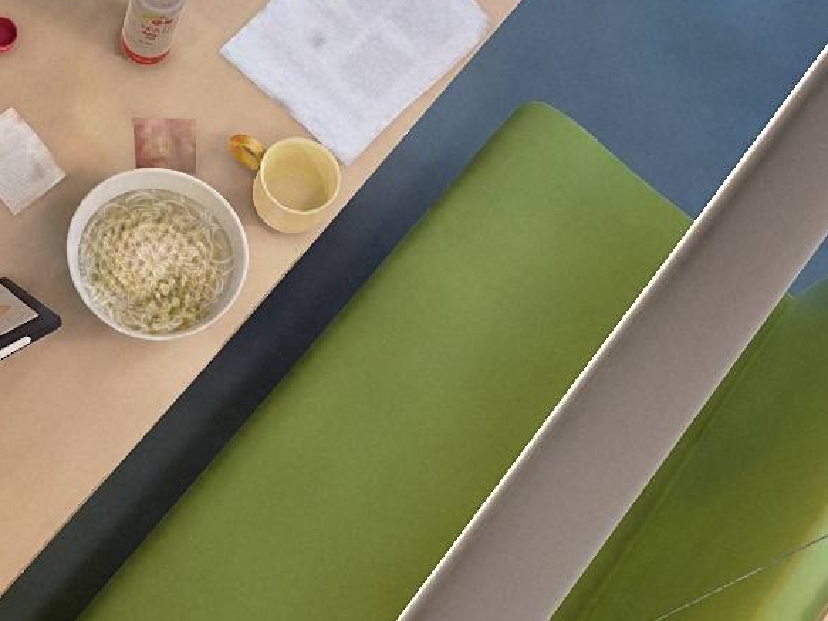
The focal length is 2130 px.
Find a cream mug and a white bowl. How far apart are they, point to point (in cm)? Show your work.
Cream mug: pixel (291, 198), depth: about 252.8 cm
White bowl: pixel (124, 243), depth: about 240.3 cm
Gap across the image: about 20.2 cm
Depth gap = 252.8 - 240.3 = 12.5 cm
Straight-line distance = sqrt(gap across the image^2 + depth gap^2) = sqrt(20.2^2 + 12.5^2) = 23.8 cm
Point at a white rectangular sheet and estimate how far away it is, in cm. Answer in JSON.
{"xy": [377, 51], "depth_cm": 261.7}
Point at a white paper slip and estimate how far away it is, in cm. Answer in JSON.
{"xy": [13, 174], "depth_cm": 249.4}
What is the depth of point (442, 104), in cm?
342.8
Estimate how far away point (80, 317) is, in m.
2.444
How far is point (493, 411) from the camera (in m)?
2.772
